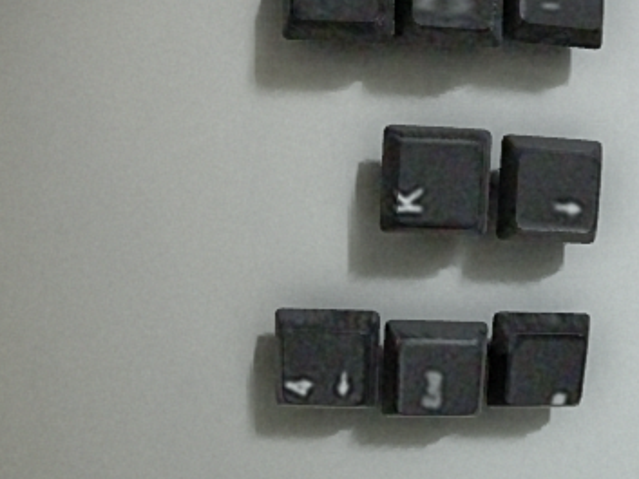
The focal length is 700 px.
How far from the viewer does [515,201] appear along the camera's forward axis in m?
0.109

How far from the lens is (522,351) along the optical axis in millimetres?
112

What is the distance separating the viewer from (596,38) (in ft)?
0.347

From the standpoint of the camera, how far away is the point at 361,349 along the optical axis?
0.373 ft

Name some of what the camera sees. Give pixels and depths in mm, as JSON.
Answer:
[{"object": "arrow keycap", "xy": [531, 194], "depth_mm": 108}, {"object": "black keycap", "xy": [415, 382], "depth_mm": 114}]

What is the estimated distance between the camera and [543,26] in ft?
0.342

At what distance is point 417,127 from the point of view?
0.366 ft

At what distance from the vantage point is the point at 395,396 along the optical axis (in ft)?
0.376

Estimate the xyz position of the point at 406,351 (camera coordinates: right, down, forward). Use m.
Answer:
(0.014, 0.018, 0.113)

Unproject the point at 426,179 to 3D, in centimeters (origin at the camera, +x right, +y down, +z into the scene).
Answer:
(1.7, -0.9, 10.9)

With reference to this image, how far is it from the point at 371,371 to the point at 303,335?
0.043 ft

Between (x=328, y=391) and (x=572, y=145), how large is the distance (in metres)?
0.058

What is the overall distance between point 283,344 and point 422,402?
25mm

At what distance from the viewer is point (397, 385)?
0.375 feet
